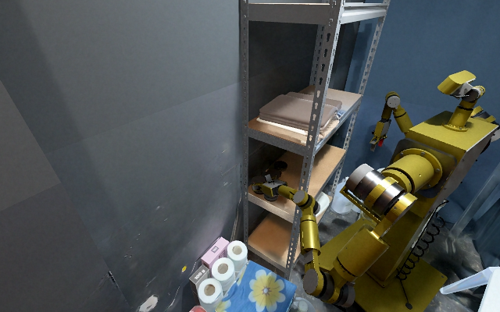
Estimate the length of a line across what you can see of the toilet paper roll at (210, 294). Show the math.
Real span ≈ 11.4 cm
Edges: (198, 286), (220, 301)
Apparent span = √((220 − 198)² + (301 − 286)²) = 27 px
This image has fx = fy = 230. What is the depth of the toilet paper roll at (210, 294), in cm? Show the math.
Depth = focal length × real span / apparent span = 230 × 11.4 / 27 = 97.1 cm
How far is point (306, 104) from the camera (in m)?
1.094
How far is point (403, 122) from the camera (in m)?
1.303
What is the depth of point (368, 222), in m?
1.503
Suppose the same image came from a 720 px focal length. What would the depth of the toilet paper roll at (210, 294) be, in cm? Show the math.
Depth = focal length × real span / apparent span = 720 × 11.4 / 27 = 304.0 cm
